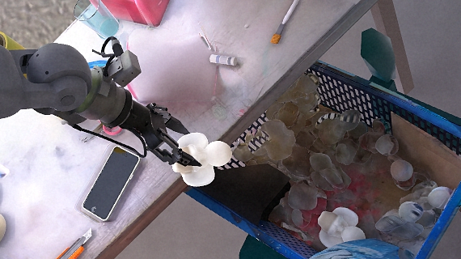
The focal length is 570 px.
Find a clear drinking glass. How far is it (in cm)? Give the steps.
Location: (83, 11)
Endpoints: (76, 2), (118, 29)
Apparent size = √((118 - 76)² + (29 - 2)²) = 50 px
Actual size ≈ 11.7 cm
Depth = focal length · actual size / apparent size = 570 · 11.7 / 50 = 133.4 cm
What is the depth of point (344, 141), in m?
1.335
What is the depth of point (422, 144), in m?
1.180
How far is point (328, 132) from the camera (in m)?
1.350
